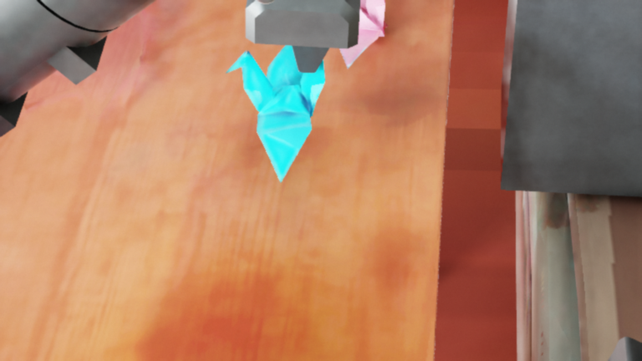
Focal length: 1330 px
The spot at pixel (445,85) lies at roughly 93.5 cm from the camera.
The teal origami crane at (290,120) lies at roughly 84.1 cm from the camera.
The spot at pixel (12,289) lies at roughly 81.1 cm from the camera.
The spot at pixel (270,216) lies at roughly 84.9 cm from the camera.
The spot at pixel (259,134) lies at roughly 83.5 cm from the camera.
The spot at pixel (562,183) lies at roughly 115.0 cm from the camera.
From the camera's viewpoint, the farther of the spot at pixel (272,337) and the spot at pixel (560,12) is the spot at pixel (560,12).
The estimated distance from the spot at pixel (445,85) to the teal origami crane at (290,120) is 14.6 cm.
